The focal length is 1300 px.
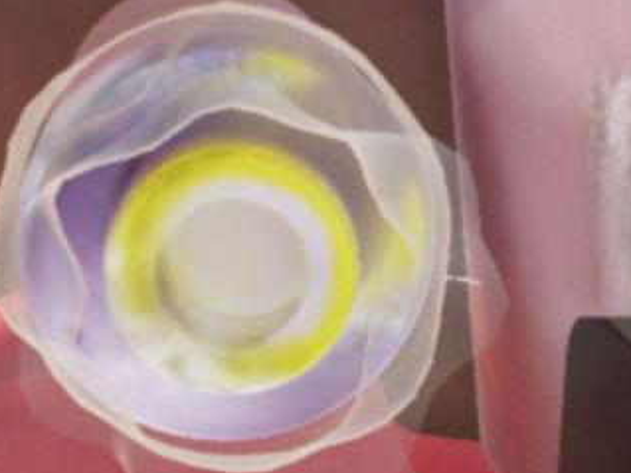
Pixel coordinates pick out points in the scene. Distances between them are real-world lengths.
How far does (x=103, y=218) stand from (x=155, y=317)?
1.3 cm

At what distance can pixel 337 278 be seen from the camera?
0.132 meters

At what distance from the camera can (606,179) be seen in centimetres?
20.4

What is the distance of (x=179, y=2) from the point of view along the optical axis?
0.593ft

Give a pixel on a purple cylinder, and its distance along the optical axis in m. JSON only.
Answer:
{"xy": [309, 303], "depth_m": 0.132}

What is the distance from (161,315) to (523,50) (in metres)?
0.096

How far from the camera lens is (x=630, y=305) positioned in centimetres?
20.7

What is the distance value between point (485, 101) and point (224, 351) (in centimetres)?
9.5

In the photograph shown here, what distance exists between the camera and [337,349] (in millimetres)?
143

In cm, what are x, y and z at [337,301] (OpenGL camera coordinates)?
(0.2, -0.7, -13.2)

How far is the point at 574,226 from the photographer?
207 millimetres

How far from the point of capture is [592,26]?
200mm

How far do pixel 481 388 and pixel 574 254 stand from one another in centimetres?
3.6

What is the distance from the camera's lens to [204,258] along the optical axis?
13.2 centimetres

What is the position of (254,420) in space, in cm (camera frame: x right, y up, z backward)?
(-0.7, -2.1, -14.6)

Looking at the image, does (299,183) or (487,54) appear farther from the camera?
(487,54)
